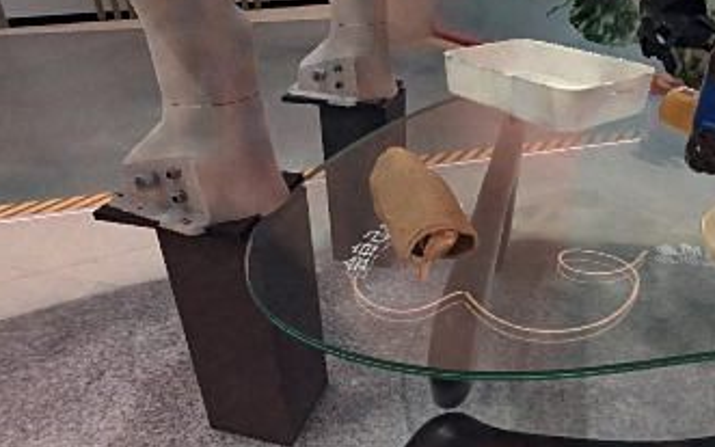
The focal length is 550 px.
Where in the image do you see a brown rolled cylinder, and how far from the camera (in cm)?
[426, 219], 55.4 cm

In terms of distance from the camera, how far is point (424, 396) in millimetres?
906

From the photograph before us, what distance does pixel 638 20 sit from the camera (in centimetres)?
158.6

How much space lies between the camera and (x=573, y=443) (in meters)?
0.703

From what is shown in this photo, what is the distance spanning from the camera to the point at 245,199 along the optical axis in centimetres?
66.5

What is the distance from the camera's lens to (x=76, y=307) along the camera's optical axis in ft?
3.880

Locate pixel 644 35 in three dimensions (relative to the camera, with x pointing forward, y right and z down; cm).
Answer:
(73.7, 40.8, -26.4)

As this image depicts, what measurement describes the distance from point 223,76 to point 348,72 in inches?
19.04

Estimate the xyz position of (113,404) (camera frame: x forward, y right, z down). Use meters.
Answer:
(0.941, -0.395, 0.300)

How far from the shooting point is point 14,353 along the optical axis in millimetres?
1071

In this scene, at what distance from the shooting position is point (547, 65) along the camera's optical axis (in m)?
1.158

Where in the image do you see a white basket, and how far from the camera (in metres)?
(571, 78), 1.110 metres

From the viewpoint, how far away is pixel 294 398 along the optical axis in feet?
2.690

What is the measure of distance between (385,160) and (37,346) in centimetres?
81.4

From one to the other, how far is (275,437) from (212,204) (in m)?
0.392
